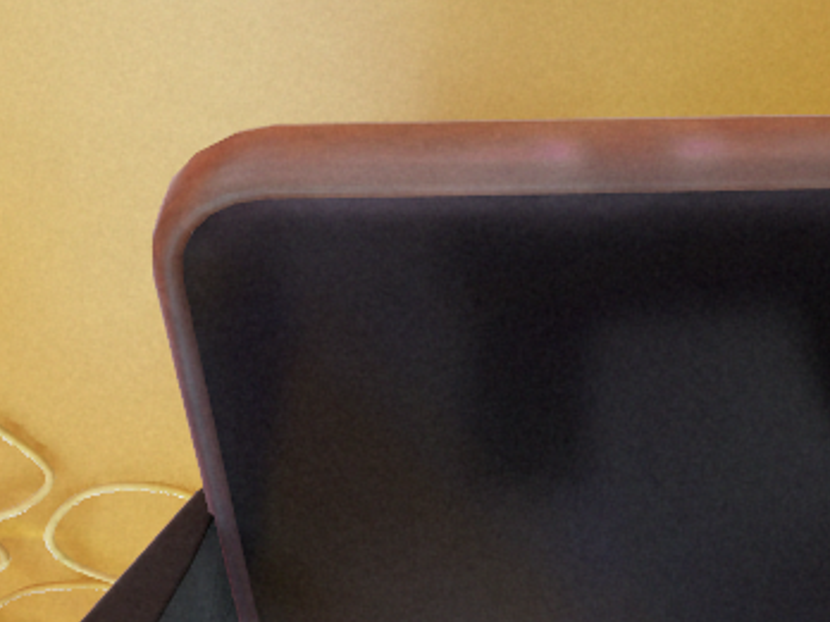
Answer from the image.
In this image, the rubber band at pixel (x=25, y=446) sits on the gripper's left.
The fingertips would come level with the rubber band at pixel (x=25, y=446) after a forward move of 2.7 inches.
